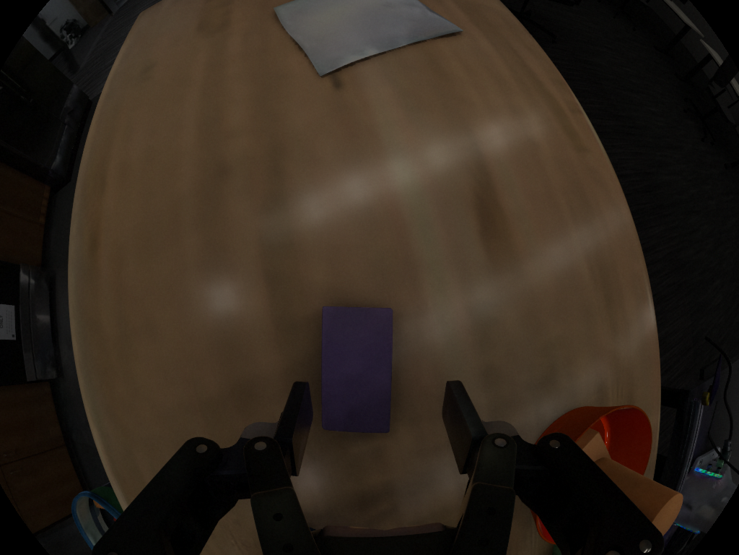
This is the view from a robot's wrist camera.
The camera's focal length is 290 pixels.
> Determine whether the purple block seen at (358, 340) is positioned farther from the camera than pixel (256, 62).
No
> Please determine how far apart pixel (417, 444) and the purple block seen at (358, 340) are. (Unit: cm)
9.6
> quick q: pixel (417, 444) under 30 cm from the cam?
Yes
